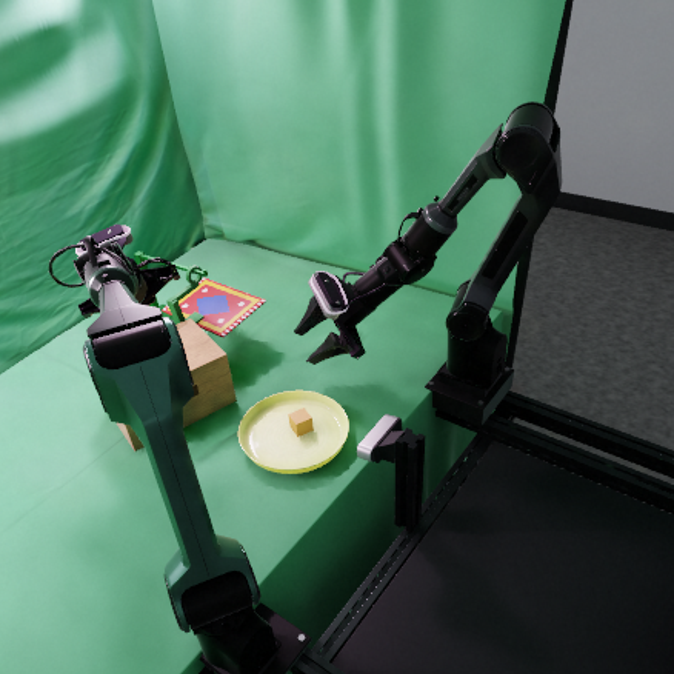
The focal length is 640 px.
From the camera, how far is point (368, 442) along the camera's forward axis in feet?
2.959

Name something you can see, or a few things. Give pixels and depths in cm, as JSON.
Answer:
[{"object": "cream yellow plate", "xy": [331, 427], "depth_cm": 106.8}]

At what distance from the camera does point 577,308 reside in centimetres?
259.2

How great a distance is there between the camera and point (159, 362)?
62.6cm

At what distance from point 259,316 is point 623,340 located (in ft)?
5.279

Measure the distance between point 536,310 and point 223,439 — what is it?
72.44 inches

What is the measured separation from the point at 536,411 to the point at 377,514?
330 mm

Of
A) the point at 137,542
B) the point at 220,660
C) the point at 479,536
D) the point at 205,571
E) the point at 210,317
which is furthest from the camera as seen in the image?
the point at 210,317

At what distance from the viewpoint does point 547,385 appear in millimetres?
2241

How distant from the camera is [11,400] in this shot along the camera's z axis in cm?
117.6

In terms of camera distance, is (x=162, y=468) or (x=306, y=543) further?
(x=306, y=543)

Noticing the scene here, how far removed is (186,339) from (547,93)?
715 mm

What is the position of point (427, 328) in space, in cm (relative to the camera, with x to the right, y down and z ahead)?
(17.5, -1.3, 128.1)

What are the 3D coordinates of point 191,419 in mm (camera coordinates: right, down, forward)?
(-254, 144, 1092)

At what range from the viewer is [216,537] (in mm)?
679

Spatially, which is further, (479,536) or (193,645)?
(479,536)

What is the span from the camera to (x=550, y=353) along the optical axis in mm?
2381

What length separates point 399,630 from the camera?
84.0 centimetres
